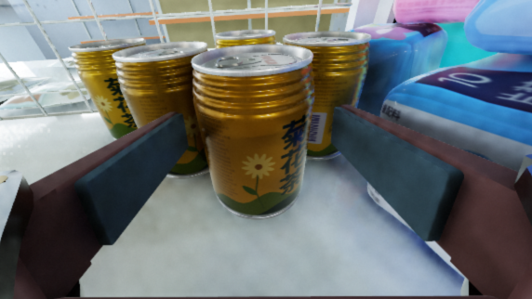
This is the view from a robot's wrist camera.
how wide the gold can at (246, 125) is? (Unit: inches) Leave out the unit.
2.1
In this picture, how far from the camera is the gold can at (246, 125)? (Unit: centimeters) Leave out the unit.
7.6
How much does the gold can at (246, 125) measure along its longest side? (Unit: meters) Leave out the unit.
0.106
